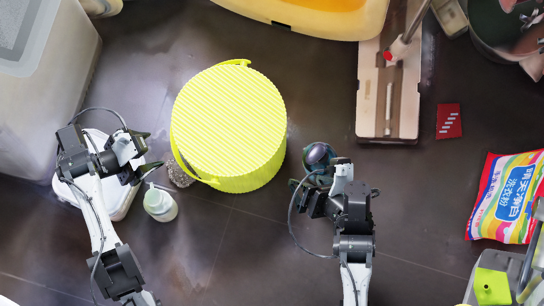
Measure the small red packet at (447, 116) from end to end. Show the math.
Real size: about 8.3 cm
Endpoints: (446, 103), (449, 137)
Size in the image = sqrt((449 - 446)^2 + (137 - 103)^2) = 34 px
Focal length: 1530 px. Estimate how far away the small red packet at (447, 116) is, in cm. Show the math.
Distance from the camera = focal length * real size / size in the image = 1530 * 8.3 / 34 = 373.5 cm
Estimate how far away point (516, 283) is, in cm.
327.5
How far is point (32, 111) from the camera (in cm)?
327.7
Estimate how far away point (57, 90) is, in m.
3.41
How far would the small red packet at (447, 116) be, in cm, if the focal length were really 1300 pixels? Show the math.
Distance from the camera = focal length * real size / size in the image = 1300 * 8.3 / 34 = 317.4 cm
